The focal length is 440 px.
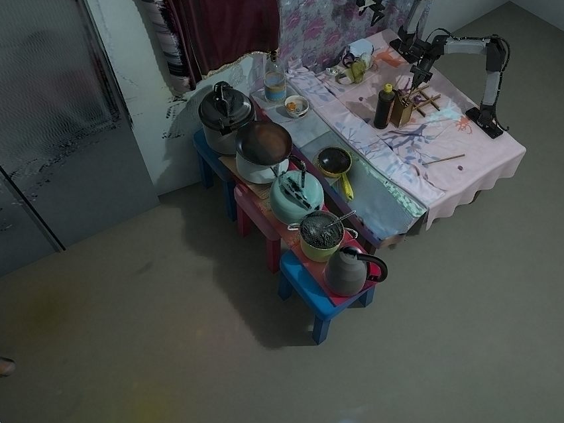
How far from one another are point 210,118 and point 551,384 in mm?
1949

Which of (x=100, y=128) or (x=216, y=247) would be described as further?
(x=216, y=247)

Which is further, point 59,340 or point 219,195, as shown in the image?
point 219,195

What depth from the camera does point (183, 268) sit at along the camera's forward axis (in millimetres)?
2285

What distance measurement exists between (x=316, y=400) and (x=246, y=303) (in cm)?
54.9

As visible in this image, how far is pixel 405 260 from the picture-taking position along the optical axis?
2328 millimetres

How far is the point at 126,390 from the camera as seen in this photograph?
1969mm

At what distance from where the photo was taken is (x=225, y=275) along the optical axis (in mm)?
2267

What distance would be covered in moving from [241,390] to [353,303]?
0.665m

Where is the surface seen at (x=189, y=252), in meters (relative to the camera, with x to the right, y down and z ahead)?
(-0.484, 0.214, 2.335)

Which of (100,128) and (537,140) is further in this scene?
(537,140)

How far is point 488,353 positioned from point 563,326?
42.5cm

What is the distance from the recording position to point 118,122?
1904 millimetres

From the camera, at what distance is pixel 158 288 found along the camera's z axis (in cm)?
222.4

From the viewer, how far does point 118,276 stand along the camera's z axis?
7.405 ft

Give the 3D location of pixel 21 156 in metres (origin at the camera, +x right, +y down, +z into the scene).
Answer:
(-1.041, -0.222, 1.778)

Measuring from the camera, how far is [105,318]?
84.23 inches
